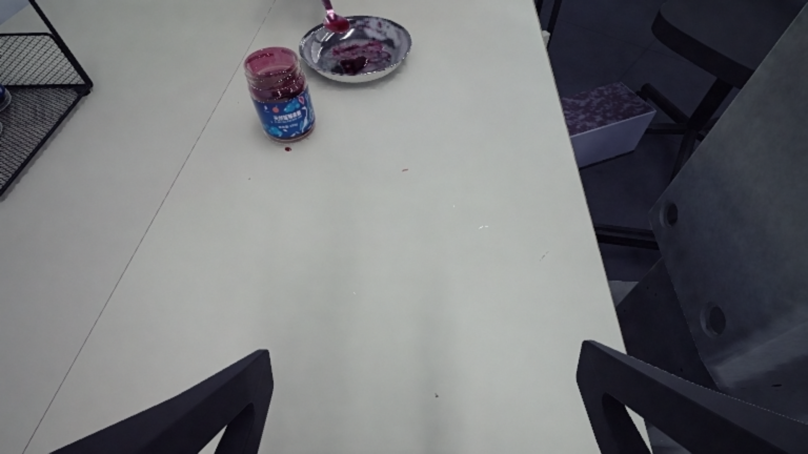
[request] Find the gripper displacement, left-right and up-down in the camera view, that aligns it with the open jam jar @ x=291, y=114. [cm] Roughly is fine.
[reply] Left: 12 centimeters, then up: 4 centimeters
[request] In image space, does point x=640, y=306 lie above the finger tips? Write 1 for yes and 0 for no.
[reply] 1
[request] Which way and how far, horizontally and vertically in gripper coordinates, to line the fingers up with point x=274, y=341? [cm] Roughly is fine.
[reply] Left: 10 centimeters, then down: 11 centimeters
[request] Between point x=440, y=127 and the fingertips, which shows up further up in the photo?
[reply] Point x=440, y=127
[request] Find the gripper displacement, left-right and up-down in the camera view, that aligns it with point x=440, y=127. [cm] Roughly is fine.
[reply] Right: 3 centimeters, then up: 2 centimeters
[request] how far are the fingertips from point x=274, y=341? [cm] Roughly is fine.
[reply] 22 centimeters
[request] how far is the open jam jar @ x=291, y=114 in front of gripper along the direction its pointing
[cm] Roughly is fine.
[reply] 32 centimeters
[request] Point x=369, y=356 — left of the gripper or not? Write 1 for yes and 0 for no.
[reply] 1
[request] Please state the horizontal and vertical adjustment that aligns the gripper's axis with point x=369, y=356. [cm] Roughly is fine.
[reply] Left: 3 centimeters, then down: 12 centimeters
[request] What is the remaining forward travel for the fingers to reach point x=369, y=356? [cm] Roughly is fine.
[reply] 14 centimeters
